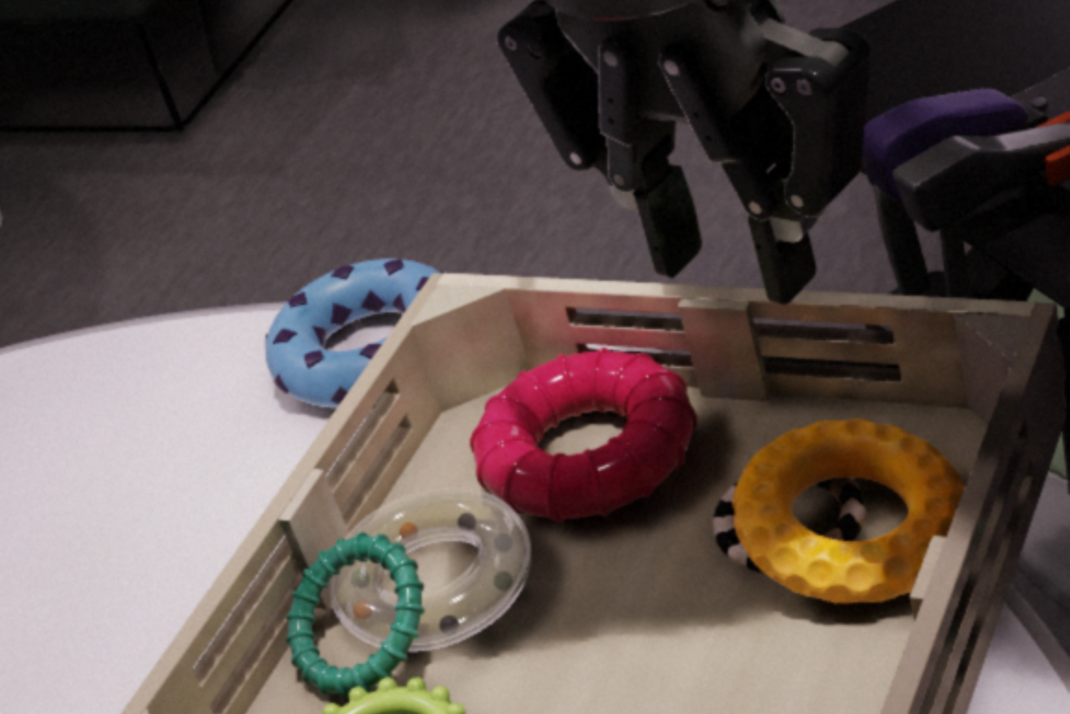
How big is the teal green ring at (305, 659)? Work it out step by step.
Physical size ≈ 6.3 cm
Edges: (316, 685), (394, 543)
Apparent size = sqrt((394 - 316)^2 + (685 - 543)^2) = 162 px
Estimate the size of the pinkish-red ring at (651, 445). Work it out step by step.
Physical size ≈ 9.5 cm
Edges: (479, 482), (687, 387)
Apparent size = sqrt((687 - 479)^2 + (482 - 387)^2) = 229 px
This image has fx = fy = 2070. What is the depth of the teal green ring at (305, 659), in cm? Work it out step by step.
Distance from the camera = focal length * physical size / apparent size = 2070 * 6.3 / 162 = 80.5 cm
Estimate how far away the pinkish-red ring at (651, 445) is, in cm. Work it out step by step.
Distance from the camera = focal length * physical size / apparent size = 2070 * 9.5 / 229 = 85.9 cm
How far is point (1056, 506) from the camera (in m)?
1.661
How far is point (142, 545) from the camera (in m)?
0.922
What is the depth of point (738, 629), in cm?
77.9
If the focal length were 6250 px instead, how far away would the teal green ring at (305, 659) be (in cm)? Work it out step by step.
Distance from the camera = focal length * physical size / apparent size = 6250 * 6.3 / 162 = 243.1 cm
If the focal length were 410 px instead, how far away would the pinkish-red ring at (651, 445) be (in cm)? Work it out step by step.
Distance from the camera = focal length * physical size / apparent size = 410 * 9.5 / 229 = 17.0 cm
